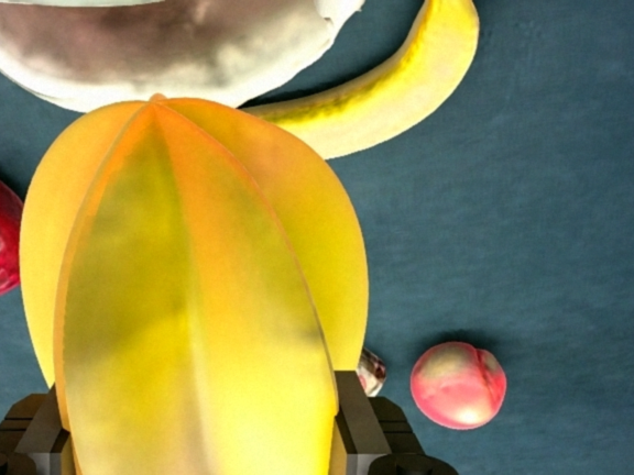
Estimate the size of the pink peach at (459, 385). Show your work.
Actual size ≈ 7.2 cm
Opposite edges: (413, 370), (502, 400)
Apparent size = √((502 - 413)² + (400 - 370)²) = 94 px
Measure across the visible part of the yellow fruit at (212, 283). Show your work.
Actual size ≈ 6.7 cm
Opposite edges: (21, 283), (368, 283)
Apparent size = 368 - 21 = 347 px
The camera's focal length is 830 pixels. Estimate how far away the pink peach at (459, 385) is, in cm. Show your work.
Distance = focal length × actual size / apparent size = 830 × 7.2 / 94 = 63.6 cm
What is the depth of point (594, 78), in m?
0.48
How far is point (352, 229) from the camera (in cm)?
15.8
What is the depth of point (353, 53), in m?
0.47
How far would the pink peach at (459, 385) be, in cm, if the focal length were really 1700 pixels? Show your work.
Distance = focal length × actual size / apparent size = 1700 × 7.2 / 94 = 130.2 cm
